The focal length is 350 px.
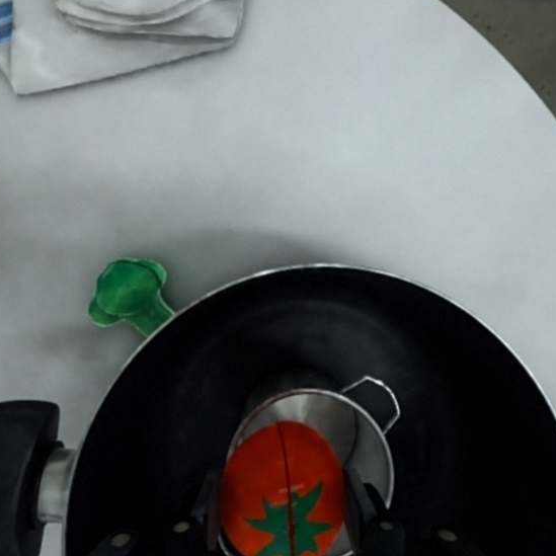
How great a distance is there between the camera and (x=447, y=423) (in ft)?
0.894

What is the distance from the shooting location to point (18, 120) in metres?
0.275

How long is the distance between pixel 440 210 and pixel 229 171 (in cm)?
17.4

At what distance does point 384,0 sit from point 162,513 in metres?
0.437

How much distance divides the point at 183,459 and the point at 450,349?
8.23 inches

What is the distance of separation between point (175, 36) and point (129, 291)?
0.685 feet

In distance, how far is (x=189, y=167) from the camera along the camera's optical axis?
27.8 cm

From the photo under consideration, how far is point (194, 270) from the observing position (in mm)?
278

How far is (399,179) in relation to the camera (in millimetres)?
281

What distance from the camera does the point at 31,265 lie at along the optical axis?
0.902 ft

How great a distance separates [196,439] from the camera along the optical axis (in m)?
0.276

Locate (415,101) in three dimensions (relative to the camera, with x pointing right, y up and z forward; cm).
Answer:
(11.5, 14.8, 28.2)

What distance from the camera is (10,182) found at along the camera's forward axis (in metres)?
0.274

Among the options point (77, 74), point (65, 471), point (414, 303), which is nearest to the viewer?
point (65, 471)

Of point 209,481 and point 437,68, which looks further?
point 437,68

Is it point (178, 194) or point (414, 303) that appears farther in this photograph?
point (178, 194)

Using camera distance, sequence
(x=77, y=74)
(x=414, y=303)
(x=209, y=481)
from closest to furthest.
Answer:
(x=209, y=481), (x=414, y=303), (x=77, y=74)

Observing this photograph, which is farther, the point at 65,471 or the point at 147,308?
the point at 147,308

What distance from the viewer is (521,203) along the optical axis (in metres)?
0.284

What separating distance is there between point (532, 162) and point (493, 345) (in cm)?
19.1

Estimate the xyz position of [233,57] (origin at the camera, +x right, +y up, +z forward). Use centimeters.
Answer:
(-3.8, 18.6, 27.8)

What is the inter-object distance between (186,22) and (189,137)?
84 mm

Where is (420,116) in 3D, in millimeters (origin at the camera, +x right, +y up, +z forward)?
(118, 135, 282)
